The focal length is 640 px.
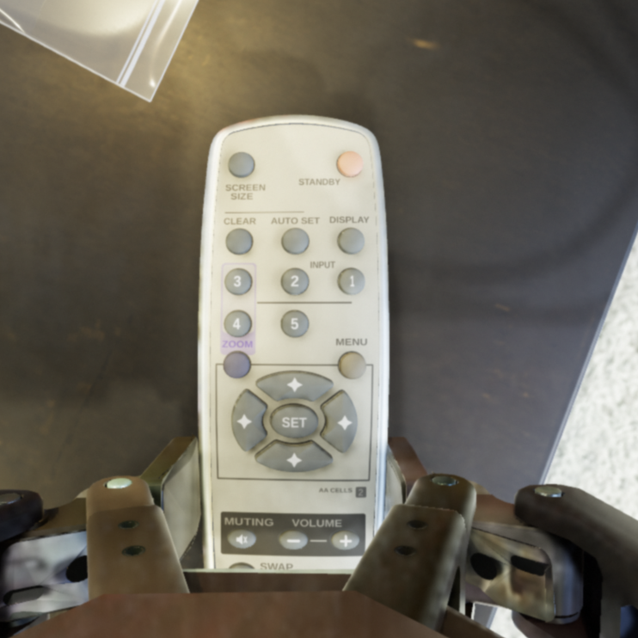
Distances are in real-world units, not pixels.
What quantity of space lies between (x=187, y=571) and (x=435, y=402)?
0.126 meters

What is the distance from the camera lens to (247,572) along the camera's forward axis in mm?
97

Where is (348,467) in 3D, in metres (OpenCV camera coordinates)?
(0.007, 0.036, 0.155)

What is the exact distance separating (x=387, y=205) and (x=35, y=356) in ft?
0.406

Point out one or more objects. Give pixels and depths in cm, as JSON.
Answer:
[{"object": "silver remote controller", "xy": [297, 433], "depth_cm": 15.3}]

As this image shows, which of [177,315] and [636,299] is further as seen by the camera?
[636,299]

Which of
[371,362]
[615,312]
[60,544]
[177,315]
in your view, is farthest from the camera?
[615,312]

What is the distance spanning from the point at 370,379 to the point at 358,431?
13mm

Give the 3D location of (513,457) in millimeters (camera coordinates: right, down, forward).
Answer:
(63, 45, 209)

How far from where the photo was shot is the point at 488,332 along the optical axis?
212 mm

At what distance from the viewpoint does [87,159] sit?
21.0 centimetres

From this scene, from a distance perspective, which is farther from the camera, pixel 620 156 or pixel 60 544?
pixel 620 156

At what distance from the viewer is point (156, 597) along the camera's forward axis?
0.132 ft

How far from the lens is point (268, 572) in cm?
9.7

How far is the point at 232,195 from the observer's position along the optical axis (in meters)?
0.164

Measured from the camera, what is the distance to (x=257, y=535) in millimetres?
153

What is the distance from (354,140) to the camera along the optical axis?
0.167 meters

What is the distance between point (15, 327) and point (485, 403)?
0.153 metres
